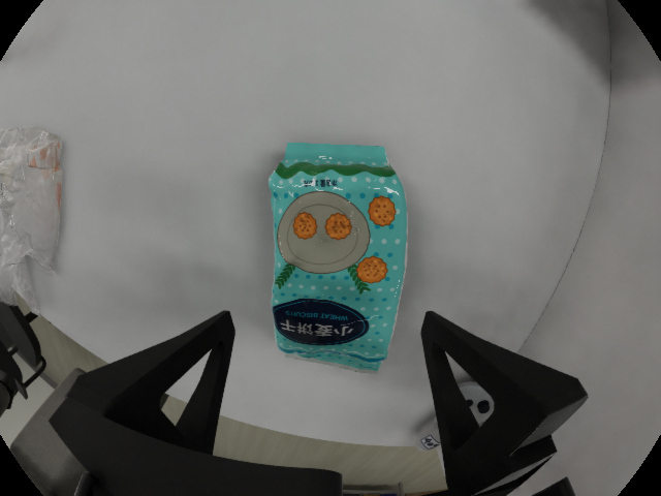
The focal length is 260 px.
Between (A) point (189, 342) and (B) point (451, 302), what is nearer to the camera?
(A) point (189, 342)

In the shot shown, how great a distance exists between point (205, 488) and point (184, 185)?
0.20m

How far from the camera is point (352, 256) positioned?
5.56 inches

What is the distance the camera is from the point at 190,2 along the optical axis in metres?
0.13

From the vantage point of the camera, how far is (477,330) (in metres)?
0.23

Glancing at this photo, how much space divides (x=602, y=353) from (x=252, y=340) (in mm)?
337

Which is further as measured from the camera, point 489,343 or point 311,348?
point 311,348

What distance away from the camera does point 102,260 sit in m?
0.20

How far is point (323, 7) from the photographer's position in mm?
137

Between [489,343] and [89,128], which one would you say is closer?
[489,343]

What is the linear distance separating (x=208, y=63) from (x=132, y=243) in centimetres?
17.1

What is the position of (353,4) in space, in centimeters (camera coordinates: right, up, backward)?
(1.8, 18.4, -13.6)

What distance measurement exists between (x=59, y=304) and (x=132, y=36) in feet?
1.17

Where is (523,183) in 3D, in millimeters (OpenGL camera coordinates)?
(168, 56, -181)

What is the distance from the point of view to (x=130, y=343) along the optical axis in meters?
0.24

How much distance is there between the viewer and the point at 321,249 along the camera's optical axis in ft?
0.47

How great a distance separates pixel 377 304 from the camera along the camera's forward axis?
0.15m
